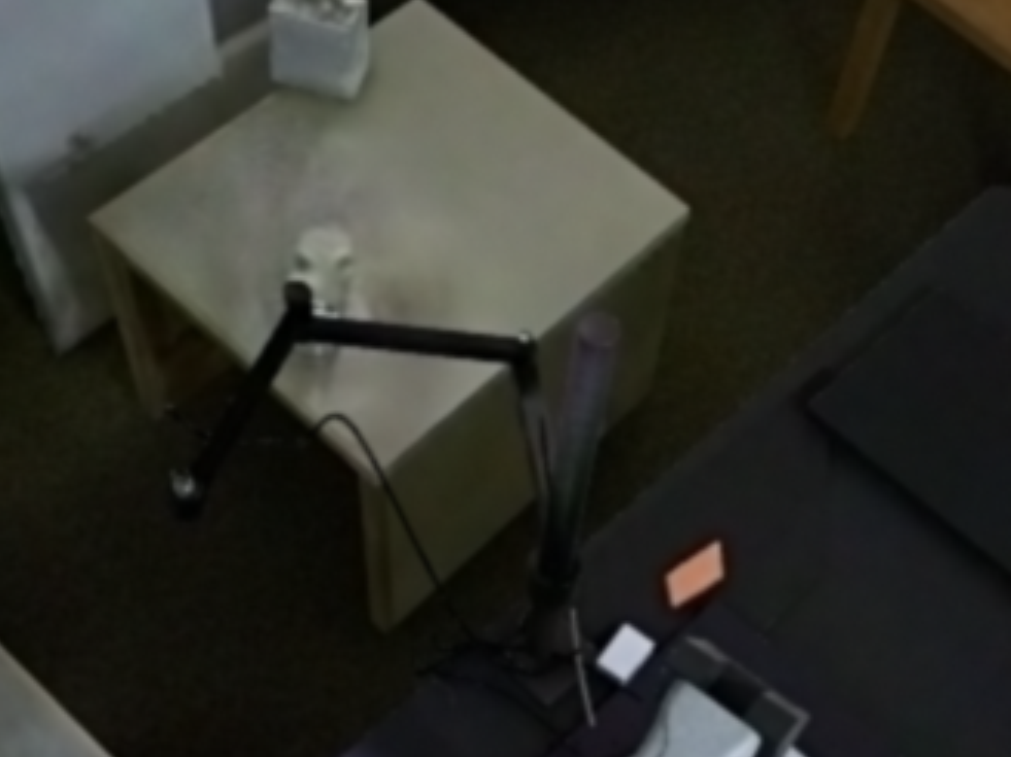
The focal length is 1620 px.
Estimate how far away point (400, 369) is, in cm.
206.8
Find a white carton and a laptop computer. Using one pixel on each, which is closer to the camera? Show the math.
White carton: pixel (329, 41), depth ≈ 219.7 cm
Laptop computer: pixel (944, 409), depth ≈ 177.6 cm
Comparison: 177.6 < 219.7
Answer: laptop computer
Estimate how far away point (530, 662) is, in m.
1.567
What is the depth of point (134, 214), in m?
2.129
